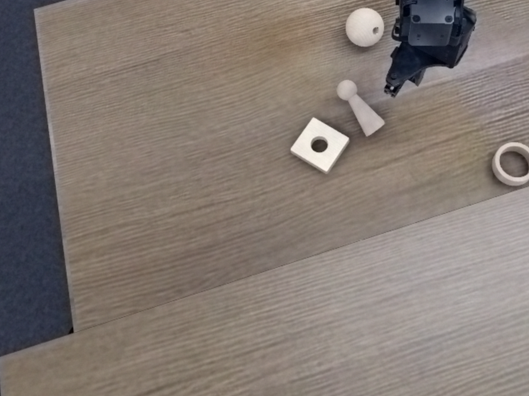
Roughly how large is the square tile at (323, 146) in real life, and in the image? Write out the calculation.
True size ≈ 4.5 cm
Edges: (301, 133), (339, 156)
Apparent size = sqrt((339 - 301)^2 + (156 - 133)^2) = 44 px
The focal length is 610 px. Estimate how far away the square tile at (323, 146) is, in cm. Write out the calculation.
Distance from the camera = focal length * true size / apparent size = 610 * 4.5 / 44 = 62.4 cm
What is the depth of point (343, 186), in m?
0.613
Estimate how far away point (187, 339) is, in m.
0.438
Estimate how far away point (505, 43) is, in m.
0.664
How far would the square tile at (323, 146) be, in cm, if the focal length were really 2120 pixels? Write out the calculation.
Distance from the camera = focal length * true size / apparent size = 2120 * 4.5 / 44 = 216.8 cm
